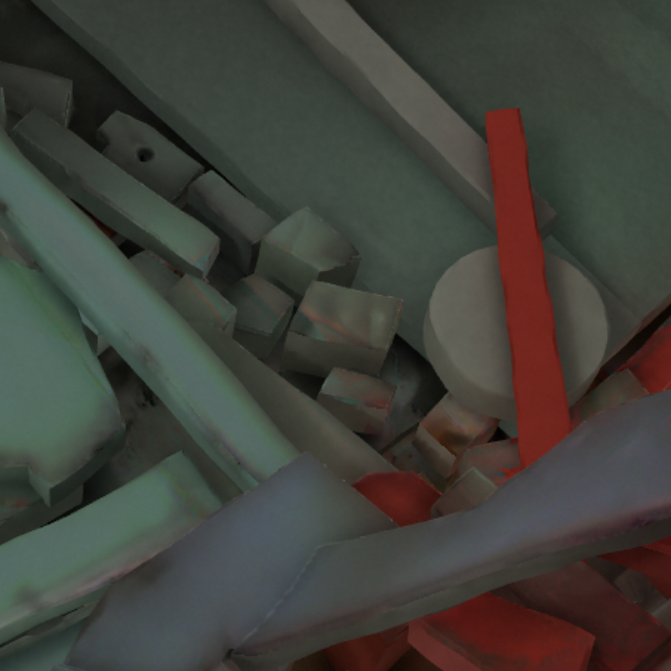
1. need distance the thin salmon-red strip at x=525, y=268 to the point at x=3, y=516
Roughly 23 cm.
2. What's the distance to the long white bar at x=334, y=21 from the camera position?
Roughly 72 cm from the viewpoint.
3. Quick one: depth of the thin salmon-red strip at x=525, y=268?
Somewhere near 66 cm.
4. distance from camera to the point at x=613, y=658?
54 cm, roughly.
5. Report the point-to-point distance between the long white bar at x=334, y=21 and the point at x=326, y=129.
About 5 cm.
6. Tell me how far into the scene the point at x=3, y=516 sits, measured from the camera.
Roughly 60 cm.
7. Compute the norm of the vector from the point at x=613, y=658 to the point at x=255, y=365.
Straight line: 18 cm.
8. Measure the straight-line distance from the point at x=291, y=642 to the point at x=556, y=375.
Around 20 cm, point to point.
